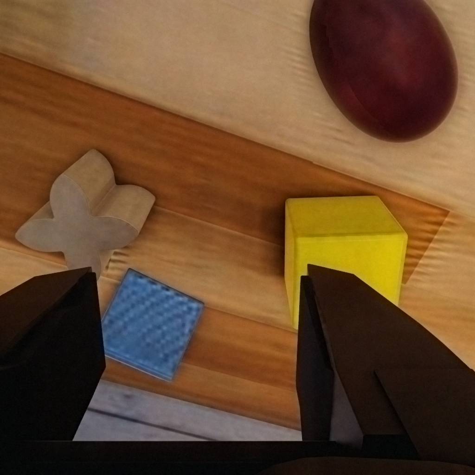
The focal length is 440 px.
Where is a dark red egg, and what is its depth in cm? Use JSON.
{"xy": [403, 54], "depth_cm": 10.4}
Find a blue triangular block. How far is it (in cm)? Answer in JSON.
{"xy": [147, 335], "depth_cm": 14.5}
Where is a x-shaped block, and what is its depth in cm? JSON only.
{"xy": [75, 218], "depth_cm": 11.3}
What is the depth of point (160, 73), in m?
0.121
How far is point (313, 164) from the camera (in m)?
0.132
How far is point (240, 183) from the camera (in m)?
0.135
